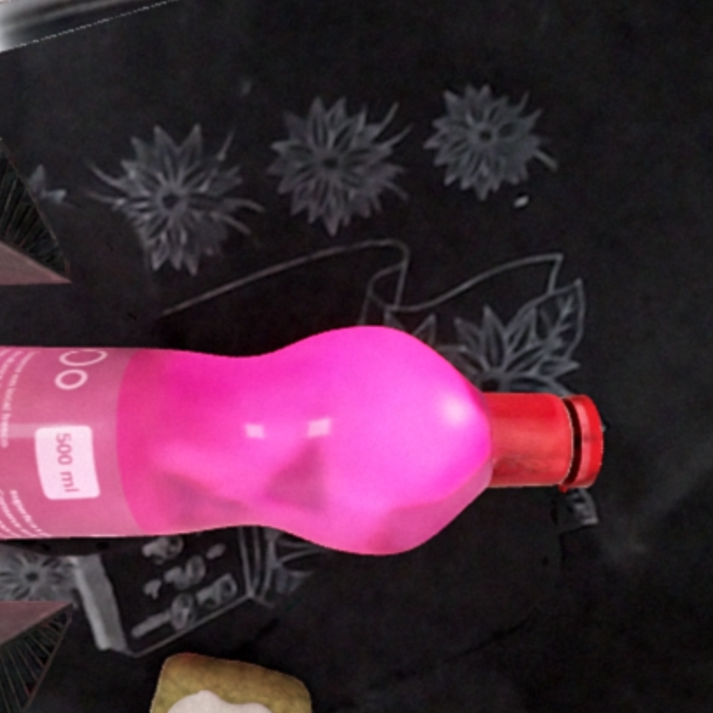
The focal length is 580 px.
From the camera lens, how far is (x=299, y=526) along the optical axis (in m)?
0.16

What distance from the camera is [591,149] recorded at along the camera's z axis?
0.686ft

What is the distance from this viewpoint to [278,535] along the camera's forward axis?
0.728 feet

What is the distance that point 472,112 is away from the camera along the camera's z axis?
8.11 inches

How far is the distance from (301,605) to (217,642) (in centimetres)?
4.1

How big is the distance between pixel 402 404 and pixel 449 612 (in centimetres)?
12.1

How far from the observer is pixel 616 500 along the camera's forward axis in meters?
0.23

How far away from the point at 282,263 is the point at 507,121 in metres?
0.08

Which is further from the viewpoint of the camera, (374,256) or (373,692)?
(373,692)

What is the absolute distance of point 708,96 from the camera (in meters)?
0.21

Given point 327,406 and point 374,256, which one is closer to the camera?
point 327,406

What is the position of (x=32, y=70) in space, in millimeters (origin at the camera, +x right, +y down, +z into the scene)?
(-110, -94, 198)

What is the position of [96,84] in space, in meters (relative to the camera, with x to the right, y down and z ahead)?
(-0.088, -0.088, 0.199)

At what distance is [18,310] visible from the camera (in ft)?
0.68

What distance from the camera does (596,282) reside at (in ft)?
0.70

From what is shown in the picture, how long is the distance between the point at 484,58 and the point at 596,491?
151 millimetres

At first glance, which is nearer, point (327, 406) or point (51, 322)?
point (327, 406)
